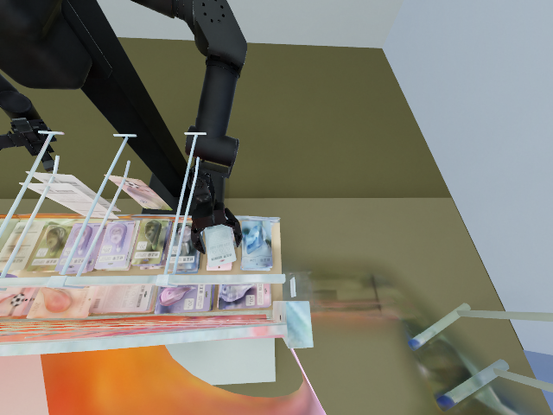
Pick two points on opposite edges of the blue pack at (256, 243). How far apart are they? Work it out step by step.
Real span: about 9.8 cm
Edges: (241, 245), (271, 243)
Apparent span = sqrt((271 - 241)^2 + (245 - 243)^2) = 30 px
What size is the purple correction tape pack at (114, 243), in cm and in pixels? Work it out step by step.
Real span: about 14.5 cm
Edges: (109, 267), (120, 221)
Apparent span = sqrt((120 - 109)^2 + (267 - 221)^2) = 47 px
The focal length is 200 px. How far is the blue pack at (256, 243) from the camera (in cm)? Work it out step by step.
Depth = focal length * real span / apparent span = 200 * 9.8 / 30 = 65.3 cm
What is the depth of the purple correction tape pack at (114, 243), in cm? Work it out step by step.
Depth = focal length * real span / apparent span = 200 * 14.5 / 47 = 61.7 cm
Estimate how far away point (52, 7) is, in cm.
47.1
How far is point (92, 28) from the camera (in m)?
0.639
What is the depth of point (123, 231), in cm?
64.0
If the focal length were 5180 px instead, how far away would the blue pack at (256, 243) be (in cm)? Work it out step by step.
Depth = focal length * real span / apparent span = 5180 * 9.8 / 30 = 1692.1 cm
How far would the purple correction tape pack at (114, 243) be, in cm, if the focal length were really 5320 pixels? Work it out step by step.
Depth = focal length * real span / apparent span = 5320 * 14.5 / 47 = 1641.3 cm
